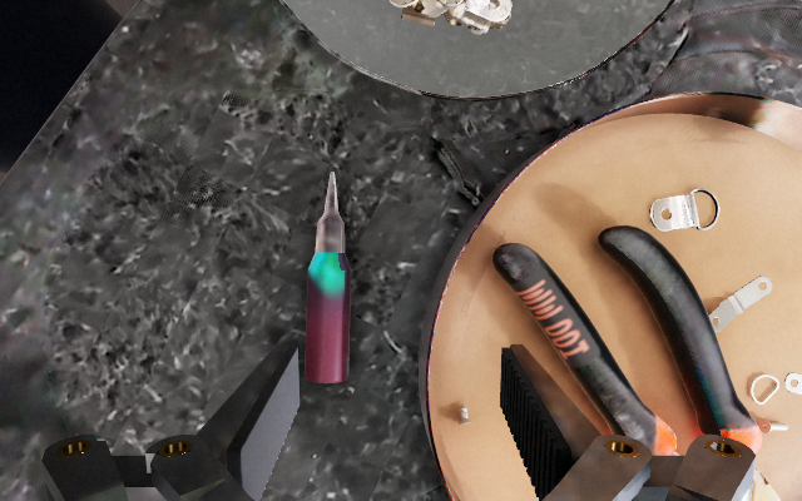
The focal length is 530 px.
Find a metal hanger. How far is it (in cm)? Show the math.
Pixel: (689, 216)
Edges: (649, 210), (719, 208)
Size in pixels = sqrt((719 - 649)**2 + (210 - 208)**2) = 70 px
Physical size ~ 3.1 cm
Distance from the camera = focal length * physical size / size in pixels = 530 * 3.1 / 70 = 23.5 cm
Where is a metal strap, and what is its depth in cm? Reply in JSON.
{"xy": [724, 317], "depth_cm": 22.5}
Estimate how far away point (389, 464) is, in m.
0.22
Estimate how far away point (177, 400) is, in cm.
22.0
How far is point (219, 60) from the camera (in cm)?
22.5
